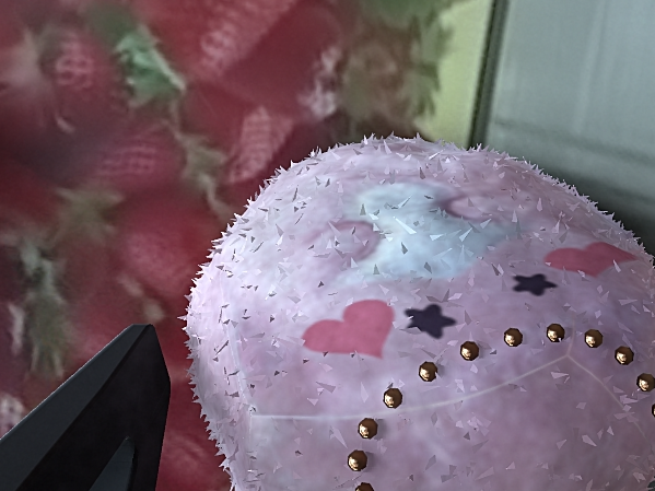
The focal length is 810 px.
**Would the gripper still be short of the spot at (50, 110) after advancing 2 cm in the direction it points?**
yes

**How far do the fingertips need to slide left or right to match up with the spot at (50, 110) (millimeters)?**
left by 74 mm

